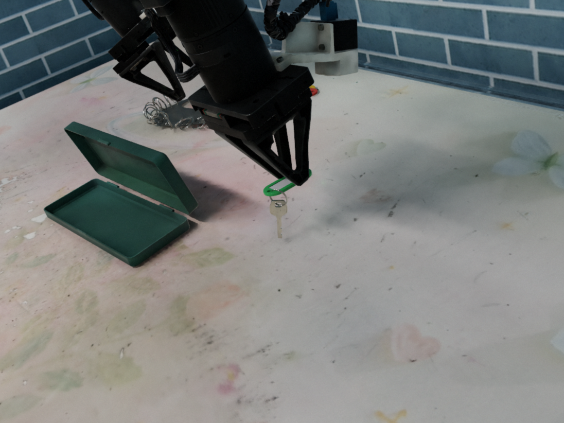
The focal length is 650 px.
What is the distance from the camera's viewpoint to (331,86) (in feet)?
2.812

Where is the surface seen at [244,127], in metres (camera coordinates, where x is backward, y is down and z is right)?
(-0.502, -0.065, -0.029)

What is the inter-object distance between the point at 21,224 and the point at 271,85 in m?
0.399

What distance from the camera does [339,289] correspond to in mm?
510

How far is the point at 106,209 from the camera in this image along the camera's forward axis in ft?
2.364

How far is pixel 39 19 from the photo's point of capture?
1192mm

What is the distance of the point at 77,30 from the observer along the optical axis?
123.8 cm

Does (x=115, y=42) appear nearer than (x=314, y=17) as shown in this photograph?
No

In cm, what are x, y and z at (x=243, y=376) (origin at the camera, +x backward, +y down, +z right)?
(-45.8, 11.6, -2.7)

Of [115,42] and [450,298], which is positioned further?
[115,42]

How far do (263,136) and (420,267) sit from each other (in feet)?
0.526

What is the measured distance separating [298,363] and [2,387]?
241 mm

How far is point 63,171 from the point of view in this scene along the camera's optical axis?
0.846 meters

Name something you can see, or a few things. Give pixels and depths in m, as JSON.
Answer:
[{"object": "grey keyring", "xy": [180, 119], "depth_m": 0.865}, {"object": "dark green case", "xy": [101, 207], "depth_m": 0.727}]

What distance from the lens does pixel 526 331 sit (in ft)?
1.398

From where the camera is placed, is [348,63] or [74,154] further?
[74,154]

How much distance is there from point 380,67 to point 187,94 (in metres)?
0.289

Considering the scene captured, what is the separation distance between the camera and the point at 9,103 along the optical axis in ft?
3.963
